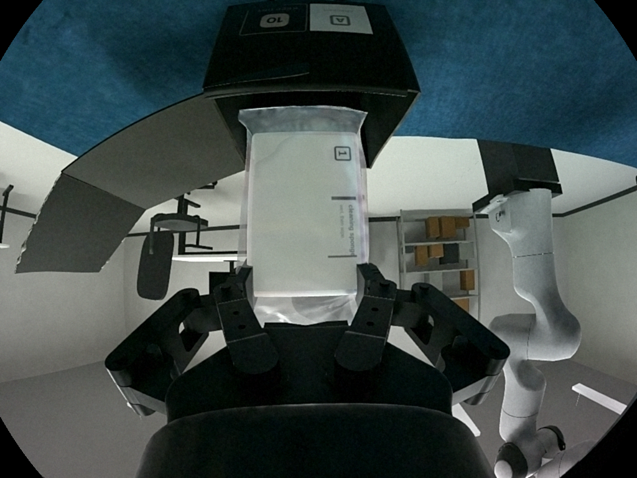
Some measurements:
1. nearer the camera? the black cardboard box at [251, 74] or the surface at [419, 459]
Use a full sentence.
In the depth comparison of the black cardboard box at [251, 74] and the surface at [419, 459], the closer one is the surface at [419, 459].
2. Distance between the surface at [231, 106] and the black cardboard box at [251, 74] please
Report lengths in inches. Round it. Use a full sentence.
The estimated distance from the black cardboard box at [251, 74] to the surface at [231, 106] is 2 inches.
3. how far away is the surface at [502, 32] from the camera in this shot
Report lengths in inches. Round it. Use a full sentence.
From the viewpoint of this photo, the surface at [502, 32] is 4 inches away.
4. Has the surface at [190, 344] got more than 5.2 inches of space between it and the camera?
no
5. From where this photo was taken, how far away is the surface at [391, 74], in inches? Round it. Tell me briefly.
The surface at [391, 74] is at a depth of 4 inches.
